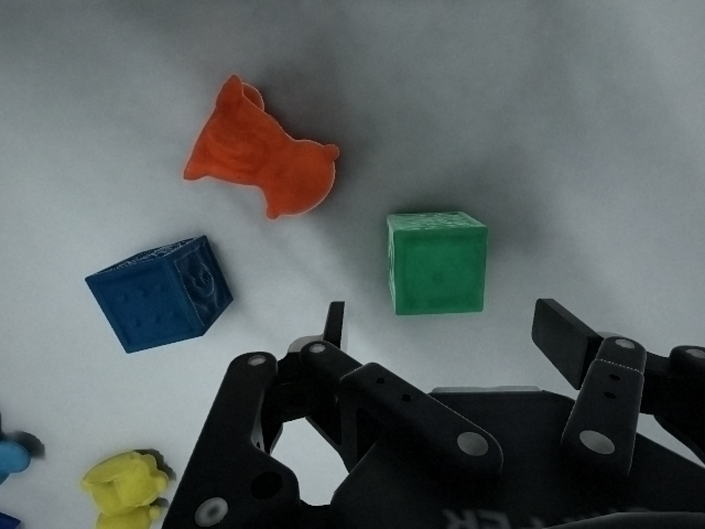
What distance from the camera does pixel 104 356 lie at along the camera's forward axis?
294mm

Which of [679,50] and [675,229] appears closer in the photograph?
[679,50]

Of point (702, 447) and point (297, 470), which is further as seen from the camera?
point (297, 470)

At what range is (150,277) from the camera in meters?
0.21

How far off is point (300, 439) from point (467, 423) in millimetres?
279

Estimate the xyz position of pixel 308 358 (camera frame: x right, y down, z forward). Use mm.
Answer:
(-13, 29, 108)

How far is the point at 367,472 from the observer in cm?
7.2

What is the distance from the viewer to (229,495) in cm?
6.6

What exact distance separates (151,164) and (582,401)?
0.27m

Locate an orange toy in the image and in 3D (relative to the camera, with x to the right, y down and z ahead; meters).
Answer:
(235, 141), at (-0.065, -0.069, 0.198)

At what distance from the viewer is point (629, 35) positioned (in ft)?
0.69

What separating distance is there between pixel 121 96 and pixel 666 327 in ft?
1.42

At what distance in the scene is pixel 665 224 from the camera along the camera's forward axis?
24.4 centimetres

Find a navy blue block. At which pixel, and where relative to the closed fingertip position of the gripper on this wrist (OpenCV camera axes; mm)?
(159,298), offset (-158, 0, 47)

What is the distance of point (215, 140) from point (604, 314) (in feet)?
0.99

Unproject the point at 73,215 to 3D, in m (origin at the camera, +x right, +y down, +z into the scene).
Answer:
(-0.199, -0.035, 0.257)

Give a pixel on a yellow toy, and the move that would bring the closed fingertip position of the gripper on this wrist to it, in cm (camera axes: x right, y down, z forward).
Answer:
[116,498], offset (-24.1, 17.9, 13.5)

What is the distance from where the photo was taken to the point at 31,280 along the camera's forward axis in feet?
0.90

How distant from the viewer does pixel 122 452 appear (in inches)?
12.81

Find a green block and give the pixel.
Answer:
[457,245]

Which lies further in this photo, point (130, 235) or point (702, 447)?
point (130, 235)
